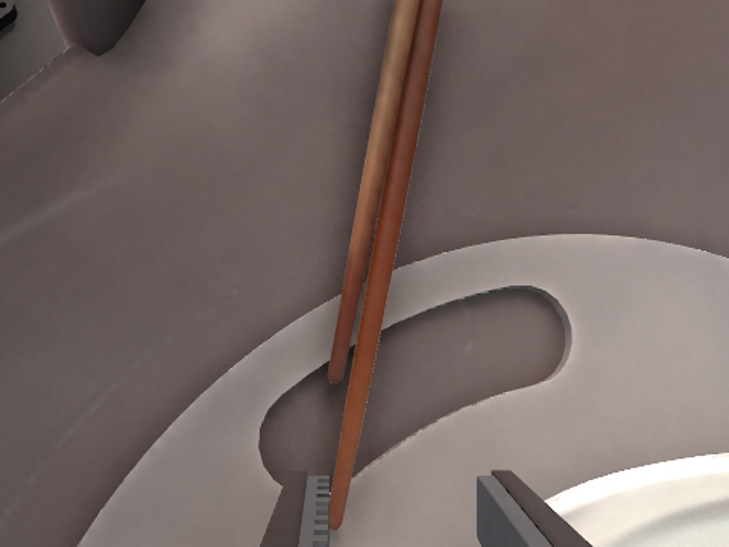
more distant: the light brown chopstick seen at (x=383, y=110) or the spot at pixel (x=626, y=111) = the spot at pixel (x=626, y=111)
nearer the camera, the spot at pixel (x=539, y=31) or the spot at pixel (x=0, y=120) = the spot at pixel (x=0, y=120)
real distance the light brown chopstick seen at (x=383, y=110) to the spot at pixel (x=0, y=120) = 4.2 inches
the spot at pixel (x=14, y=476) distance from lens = 6.3 inches
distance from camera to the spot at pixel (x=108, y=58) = 7.5 inches
